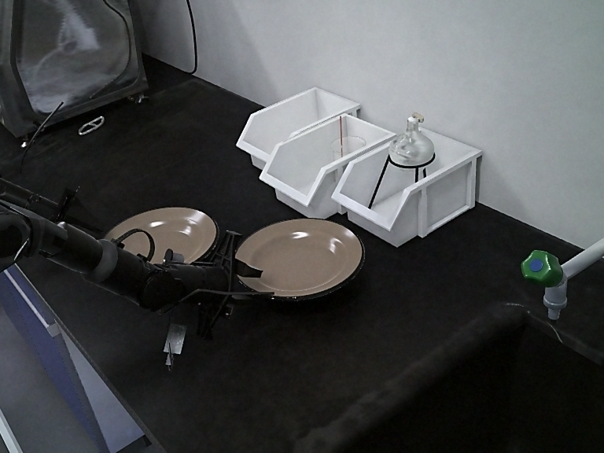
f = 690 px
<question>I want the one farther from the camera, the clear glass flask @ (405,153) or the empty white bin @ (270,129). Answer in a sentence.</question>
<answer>Between the clear glass flask @ (405,153) and the empty white bin @ (270,129), the one lying at greater depth is the empty white bin.</answer>
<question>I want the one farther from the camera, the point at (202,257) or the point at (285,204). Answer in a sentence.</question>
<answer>Between the point at (202,257) and the point at (285,204), the one lying at greater depth is the point at (285,204).</answer>
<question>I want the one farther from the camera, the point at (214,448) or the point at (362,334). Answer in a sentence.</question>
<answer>Between the point at (214,448) and the point at (362,334), the one lying at greater depth is the point at (362,334).</answer>
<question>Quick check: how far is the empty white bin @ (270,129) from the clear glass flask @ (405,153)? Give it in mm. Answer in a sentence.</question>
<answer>As the crow flies, the empty white bin @ (270,129) to the clear glass flask @ (405,153) is 423 mm.</answer>
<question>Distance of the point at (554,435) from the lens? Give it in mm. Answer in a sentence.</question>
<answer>In this image, the depth of the point at (554,435) is roughly 1168 mm.</answer>
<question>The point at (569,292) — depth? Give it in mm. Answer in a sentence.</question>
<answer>The distance from the camera to the point at (569,292) is 1119 mm.</answer>
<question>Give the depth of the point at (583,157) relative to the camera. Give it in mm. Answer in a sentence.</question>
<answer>Along the camera's viewing axis, the point at (583,157) is 1125 mm out.</answer>
